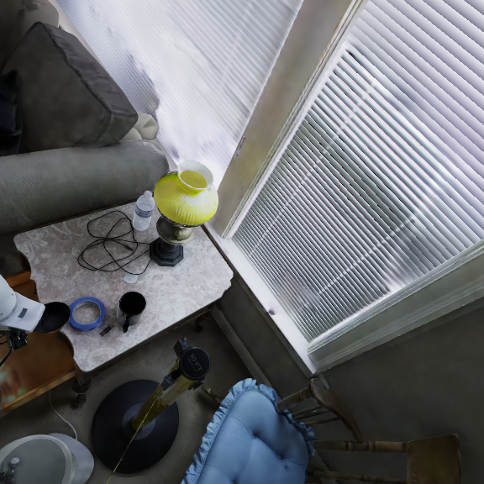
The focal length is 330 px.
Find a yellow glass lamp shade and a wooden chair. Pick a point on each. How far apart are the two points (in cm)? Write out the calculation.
Yellow glass lamp shade: at (186, 190), depth ~ 96.7 cm
Wooden chair: at (436, 469), depth ~ 92.9 cm
Gap in the image plane ~ 106.7 cm
Depth gap = 96.7 - 92.9 = 3.8 cm
Straight-line distance = sqrt(gap in the image plane**2 + depth gap**2) = sqrt(106.7**2 + 3.8**2) = 106.8 cm
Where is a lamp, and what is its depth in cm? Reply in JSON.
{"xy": [169, 237], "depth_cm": 112.9}
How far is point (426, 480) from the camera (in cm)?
93.1
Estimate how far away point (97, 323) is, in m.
1.035
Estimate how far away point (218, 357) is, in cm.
172.6
